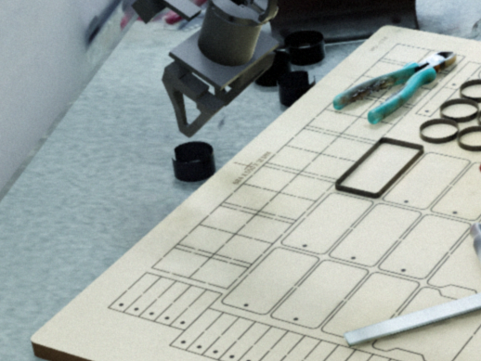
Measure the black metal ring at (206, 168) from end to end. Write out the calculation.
Actual size ~ 4.5 cm
Endpoints: (172, 165), (214, 158)
Size in pixels = sqrt((214 - 172)**2 + (165 - 158)**2) = 43 px
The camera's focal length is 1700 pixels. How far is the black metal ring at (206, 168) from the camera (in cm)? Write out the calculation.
Depth = focal length * actual size / size in pixels = 1700 * 4.5 / 43 = 177.9 cm
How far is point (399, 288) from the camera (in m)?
1.593
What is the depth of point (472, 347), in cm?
150.5
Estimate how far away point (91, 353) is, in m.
1.562
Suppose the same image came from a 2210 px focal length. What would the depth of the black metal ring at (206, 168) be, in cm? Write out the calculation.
Depth = focal length * actual size / size in pixels = 2210 * 4.5 / 43 = 231.3 cm
